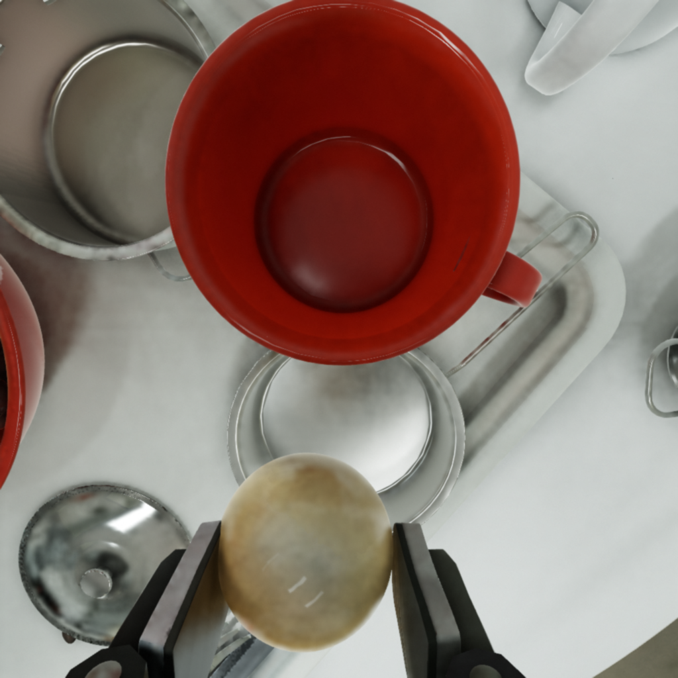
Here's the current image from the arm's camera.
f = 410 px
the egg at column 280, row 562–the red mug at column 388, row 221 distance - 144 mm
the red mug at column 388, row 221 distance from lens - 181 mm
the egg at column 280, row 562 camera range - 78 mm
the spot at pixel column 298, row 1 z distance from camera - 96 mm
